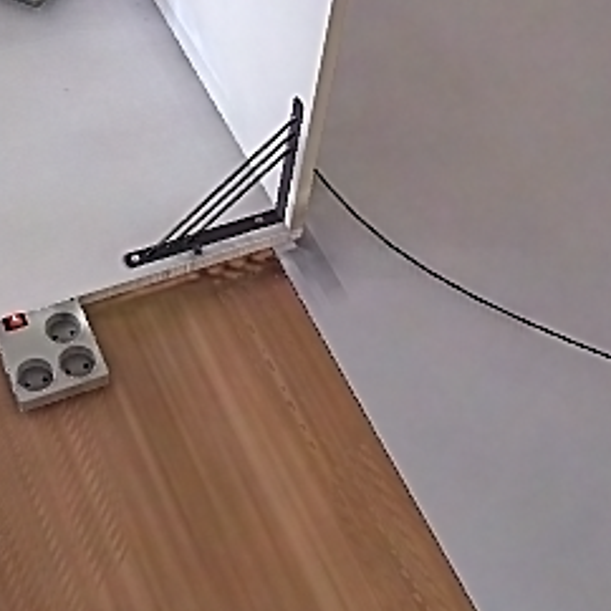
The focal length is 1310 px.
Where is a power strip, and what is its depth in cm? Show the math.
Pixel: (56, 342)
Opposite edges: (5, 368), (94, 338)
Size in pixels = √((94 − 5)² + (368 − 338)²) = 94 px
Actual size ≈ 9.6 cm
Depth = focal length × actual size / size in pixels = 1310 × 9.6 / 94 = 133.8 cm
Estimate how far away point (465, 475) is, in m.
1.31
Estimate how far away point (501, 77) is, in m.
1.71
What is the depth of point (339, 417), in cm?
134.6
